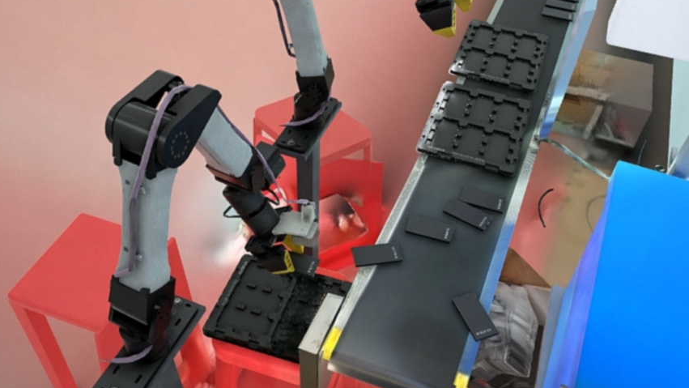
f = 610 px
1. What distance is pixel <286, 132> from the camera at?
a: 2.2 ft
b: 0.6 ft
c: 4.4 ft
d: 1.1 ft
c
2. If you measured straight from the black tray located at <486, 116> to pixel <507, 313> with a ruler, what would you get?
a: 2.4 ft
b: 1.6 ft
b
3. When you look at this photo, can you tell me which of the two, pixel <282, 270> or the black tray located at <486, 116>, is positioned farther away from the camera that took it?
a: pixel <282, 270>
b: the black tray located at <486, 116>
b
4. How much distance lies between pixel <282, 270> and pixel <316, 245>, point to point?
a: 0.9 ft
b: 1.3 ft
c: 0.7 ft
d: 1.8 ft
d
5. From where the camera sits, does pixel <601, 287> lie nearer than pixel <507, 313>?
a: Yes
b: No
a
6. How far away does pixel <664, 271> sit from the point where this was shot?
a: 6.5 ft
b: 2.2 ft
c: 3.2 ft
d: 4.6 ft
c
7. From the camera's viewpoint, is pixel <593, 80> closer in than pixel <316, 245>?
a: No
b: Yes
a
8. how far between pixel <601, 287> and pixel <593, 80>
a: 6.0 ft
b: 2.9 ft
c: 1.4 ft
a
